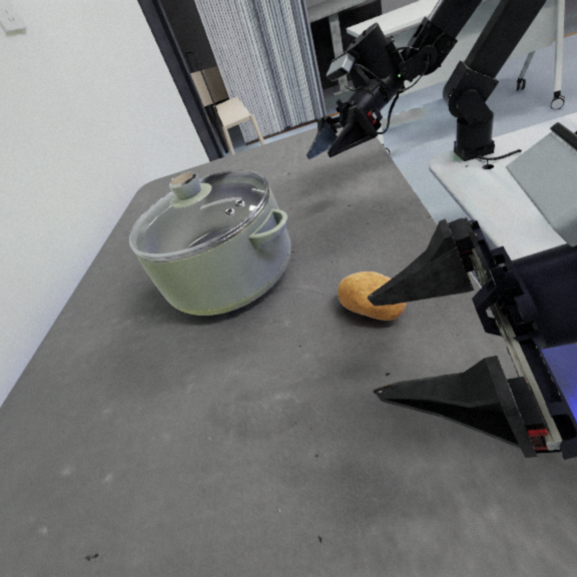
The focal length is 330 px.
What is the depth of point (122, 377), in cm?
51.4
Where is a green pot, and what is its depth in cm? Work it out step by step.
Location: (255, 260)
Edge pixels: (160, 291), (287, 231)
Size in the image = sqrt((287 - 160)^2 + (291 - 231)^2) = 140 px
Actual size ≈ 22.3 cm
Depth = focal length * actual size / size in the image = 330 * 22.3 / 140 = 52.6 cm
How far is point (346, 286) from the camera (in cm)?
44.4
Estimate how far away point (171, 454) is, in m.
0.397
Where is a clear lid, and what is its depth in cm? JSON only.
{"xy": [205, 212], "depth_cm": 46.7}
